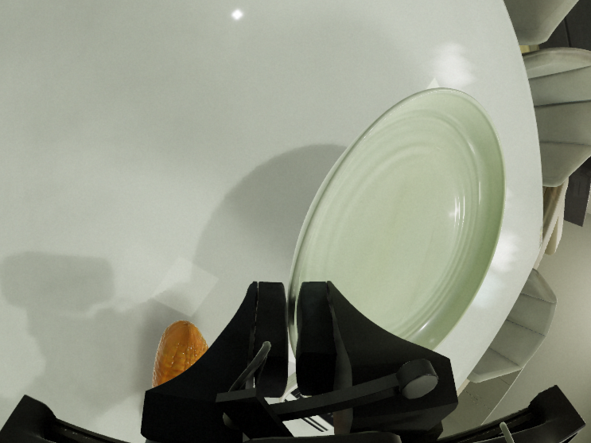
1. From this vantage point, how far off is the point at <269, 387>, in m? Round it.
0.08 meters
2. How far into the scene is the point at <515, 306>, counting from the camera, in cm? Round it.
82 centimeters
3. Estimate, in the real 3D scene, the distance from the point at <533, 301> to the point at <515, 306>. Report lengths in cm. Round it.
8 centimeters
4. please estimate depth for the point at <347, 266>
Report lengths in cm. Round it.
15 centimeters
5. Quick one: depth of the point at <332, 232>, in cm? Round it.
14 centimeters
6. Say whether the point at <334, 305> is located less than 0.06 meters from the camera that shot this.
no
